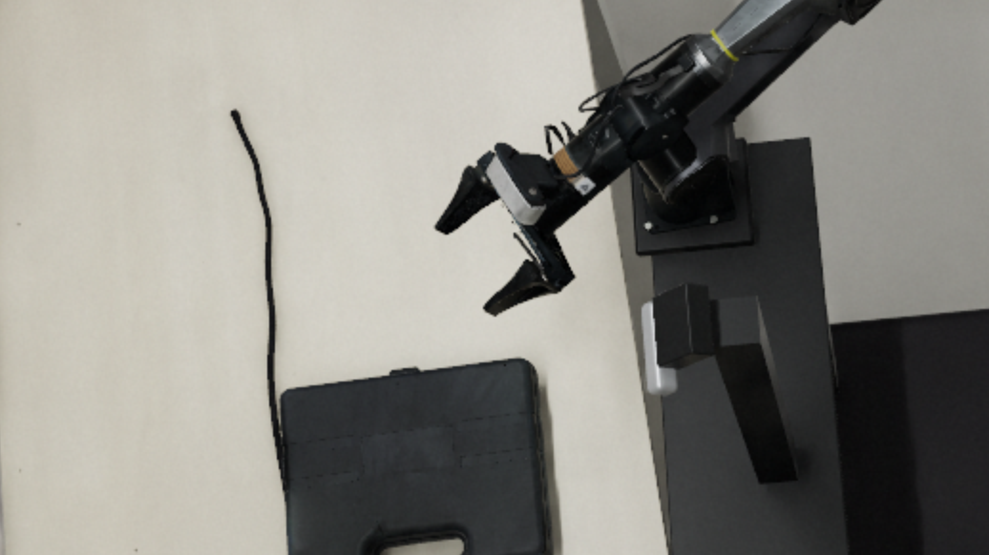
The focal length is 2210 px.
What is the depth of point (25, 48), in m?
2.555
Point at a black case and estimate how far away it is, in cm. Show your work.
Location: (440, 430)
Endpoints: (286, 488), (545, 464)
Size in pixels = √((545 - 286)² + (488 - 464)²) = 260 px
True size ≈ 27.1 cm
Distance from the camera = focal length × true size / size in pixels = 2210 × 27.1 / 260 = 230.3 cm
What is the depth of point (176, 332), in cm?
241.8
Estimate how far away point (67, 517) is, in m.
2.367
